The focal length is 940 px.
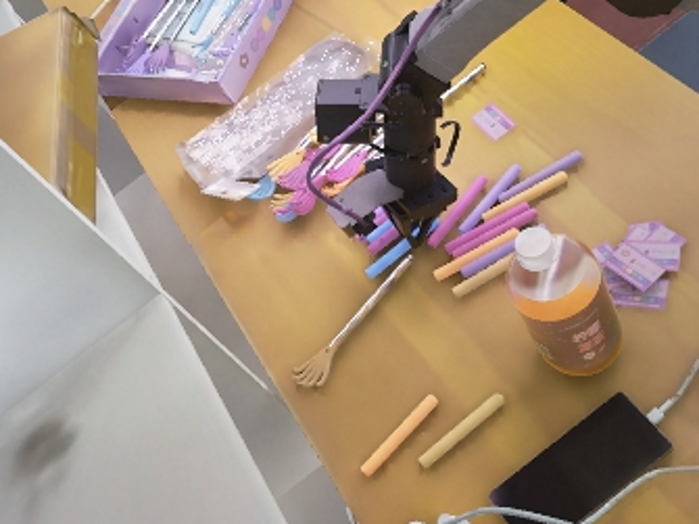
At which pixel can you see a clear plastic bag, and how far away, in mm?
(238, 140), 1299 mm

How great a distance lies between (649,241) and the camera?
3.285ft

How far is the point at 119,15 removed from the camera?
5.136 ft

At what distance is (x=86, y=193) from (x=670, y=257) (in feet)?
2.06

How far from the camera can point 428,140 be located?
3.292 ft

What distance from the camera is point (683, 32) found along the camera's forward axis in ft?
4.99

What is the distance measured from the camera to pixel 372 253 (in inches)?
44.95

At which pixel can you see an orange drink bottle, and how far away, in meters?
[581,299], 0.842 meters

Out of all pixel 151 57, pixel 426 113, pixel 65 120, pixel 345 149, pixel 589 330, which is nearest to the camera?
pixel 589 330

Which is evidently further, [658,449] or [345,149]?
[345,149]

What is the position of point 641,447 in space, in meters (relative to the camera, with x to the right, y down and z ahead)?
(0.272, 0.172, 0.890)

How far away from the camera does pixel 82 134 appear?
1.07 m

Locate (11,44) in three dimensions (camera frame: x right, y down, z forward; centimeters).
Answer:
(-42.1, -27.0, 115.6)

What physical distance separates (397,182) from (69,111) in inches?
15.06

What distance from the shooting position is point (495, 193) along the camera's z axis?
1110 mm

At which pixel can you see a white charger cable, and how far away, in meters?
[656,412], 0.903 meters

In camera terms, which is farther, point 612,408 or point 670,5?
point 612,408

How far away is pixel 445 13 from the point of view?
0.87m

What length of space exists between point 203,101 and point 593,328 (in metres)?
0.78

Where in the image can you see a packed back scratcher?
[213, 34]

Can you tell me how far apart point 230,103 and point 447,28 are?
1.997 feet
